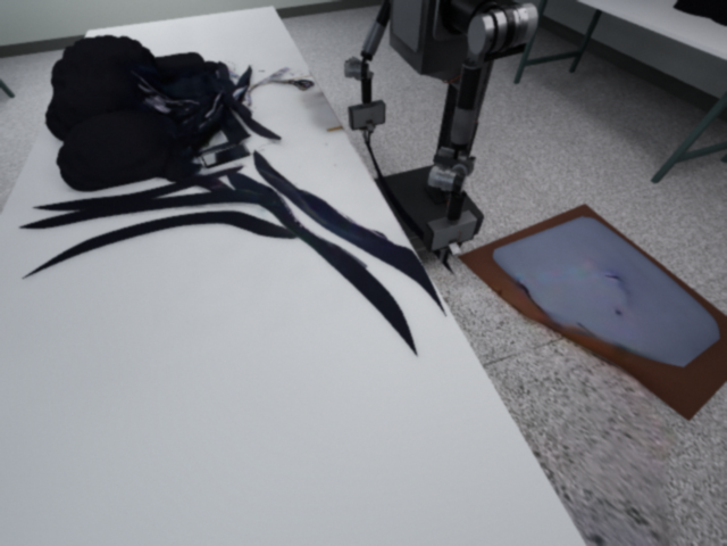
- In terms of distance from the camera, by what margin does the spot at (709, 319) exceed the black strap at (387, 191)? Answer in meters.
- 0.38 meters
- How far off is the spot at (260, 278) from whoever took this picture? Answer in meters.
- 0.88 meters
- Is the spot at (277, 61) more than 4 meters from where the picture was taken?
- no
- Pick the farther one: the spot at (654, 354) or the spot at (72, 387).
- the spot at (654, 354)
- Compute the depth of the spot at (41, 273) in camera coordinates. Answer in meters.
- 0.91 meters
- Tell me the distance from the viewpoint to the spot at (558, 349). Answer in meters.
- 1.63 meters
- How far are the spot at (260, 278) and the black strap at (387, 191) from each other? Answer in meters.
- 0.65 meters
